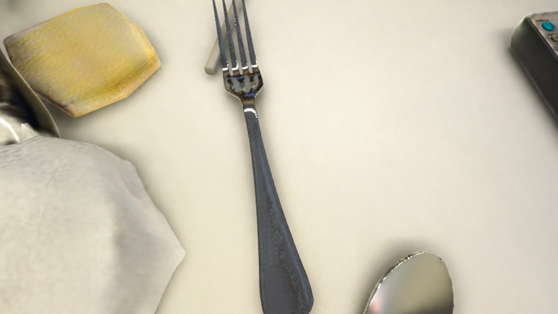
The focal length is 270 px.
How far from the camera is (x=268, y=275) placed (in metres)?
0.116

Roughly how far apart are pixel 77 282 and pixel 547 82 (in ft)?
0.833

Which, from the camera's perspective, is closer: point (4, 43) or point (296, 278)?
point (296, 278)

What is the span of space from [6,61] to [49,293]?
0.388 ft

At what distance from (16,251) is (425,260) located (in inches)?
5.79

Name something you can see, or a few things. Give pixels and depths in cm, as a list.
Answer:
- metal utensil (293, 299): 11.1 cm
- yellow block (72, 68): 15.8 cm

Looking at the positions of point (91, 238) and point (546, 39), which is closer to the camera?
point (91, 238)

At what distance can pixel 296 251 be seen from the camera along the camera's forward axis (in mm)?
122

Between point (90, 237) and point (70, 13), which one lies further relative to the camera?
point (70, 13)

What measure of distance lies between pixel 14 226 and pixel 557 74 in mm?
267

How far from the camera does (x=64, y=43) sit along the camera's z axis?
0.166 meters

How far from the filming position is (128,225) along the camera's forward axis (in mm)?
105

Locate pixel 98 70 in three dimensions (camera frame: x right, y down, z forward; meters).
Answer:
(-0.101, -0.048, 0.158)

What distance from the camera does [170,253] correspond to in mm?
118

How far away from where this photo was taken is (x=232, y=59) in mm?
174

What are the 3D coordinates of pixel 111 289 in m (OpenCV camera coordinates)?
(-0.058, 0.047, 0.093)

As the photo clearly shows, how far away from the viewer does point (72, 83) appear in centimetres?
15.3

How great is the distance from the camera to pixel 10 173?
9.8 centimetres
